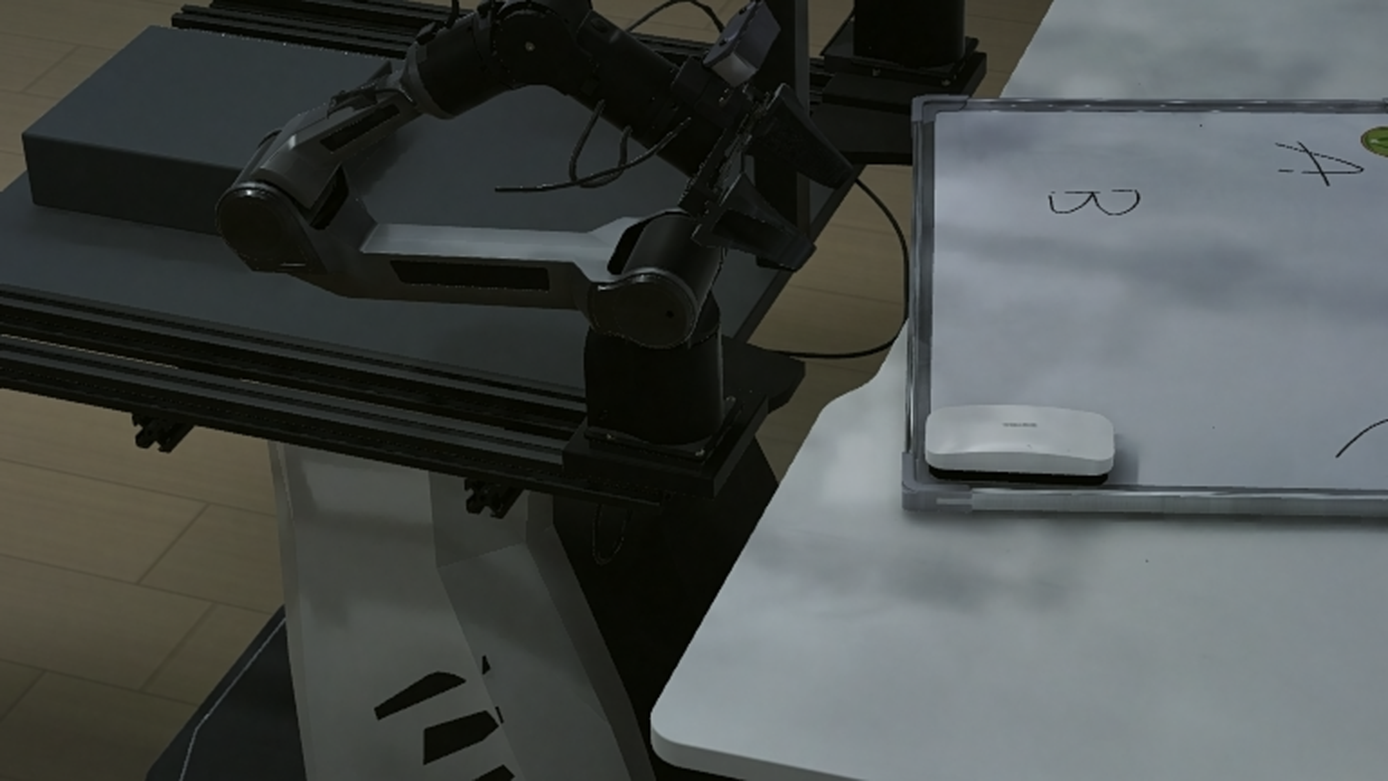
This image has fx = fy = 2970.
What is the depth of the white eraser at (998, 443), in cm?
204.3
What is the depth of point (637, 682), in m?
2.52
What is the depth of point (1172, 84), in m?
2.58
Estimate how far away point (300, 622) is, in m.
2.52
